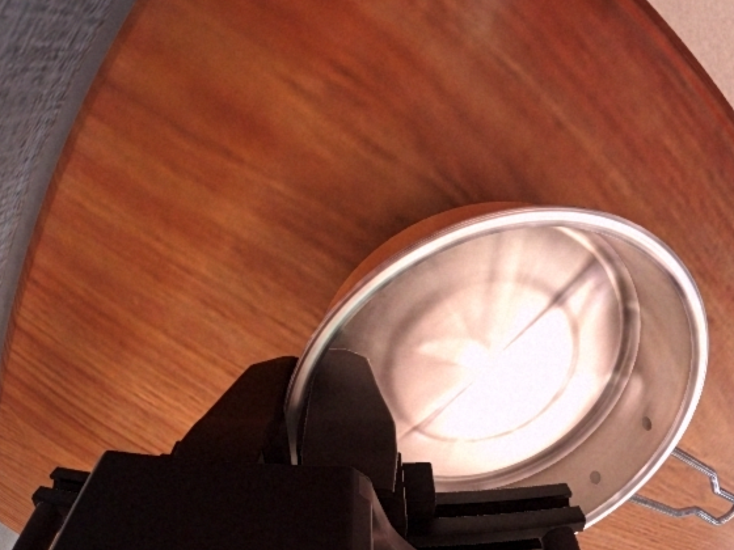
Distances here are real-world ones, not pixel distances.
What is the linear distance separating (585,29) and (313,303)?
0.115 m

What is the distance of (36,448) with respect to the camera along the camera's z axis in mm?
176

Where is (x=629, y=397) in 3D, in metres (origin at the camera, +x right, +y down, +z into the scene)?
(0.075, 0.034, 0.118)

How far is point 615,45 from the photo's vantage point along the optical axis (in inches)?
4.48

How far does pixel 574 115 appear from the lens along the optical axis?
0.403 ft

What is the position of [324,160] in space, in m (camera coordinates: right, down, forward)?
(-0.012, -0.032, 0.129)

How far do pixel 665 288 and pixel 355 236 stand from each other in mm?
84

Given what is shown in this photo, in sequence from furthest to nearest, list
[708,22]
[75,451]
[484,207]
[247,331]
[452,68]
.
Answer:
[708,22] > [75,451] > [247,331] > [452,68] > [484,207]

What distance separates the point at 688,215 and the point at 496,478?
108 millimetres

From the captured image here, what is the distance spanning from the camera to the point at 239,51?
0.116m

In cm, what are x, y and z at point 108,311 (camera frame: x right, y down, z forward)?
(-8.9, 1.2, 14.7)

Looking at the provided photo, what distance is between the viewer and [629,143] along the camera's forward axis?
0.125 metres

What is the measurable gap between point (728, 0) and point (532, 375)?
3.156 feet

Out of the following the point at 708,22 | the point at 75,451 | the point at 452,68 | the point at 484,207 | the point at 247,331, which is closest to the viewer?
the point at 484,207

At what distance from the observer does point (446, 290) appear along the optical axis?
0.361 ft

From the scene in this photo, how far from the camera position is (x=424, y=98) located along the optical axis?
122 millimetres

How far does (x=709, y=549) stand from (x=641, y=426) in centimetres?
23.3

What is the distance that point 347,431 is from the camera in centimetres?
7.7

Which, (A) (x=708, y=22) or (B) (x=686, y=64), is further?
(A) (x=708, y=22)

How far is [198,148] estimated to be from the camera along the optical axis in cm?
12.7

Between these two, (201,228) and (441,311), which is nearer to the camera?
(441,311)

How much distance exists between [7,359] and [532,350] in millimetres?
198

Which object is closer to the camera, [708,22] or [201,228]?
[201,228]
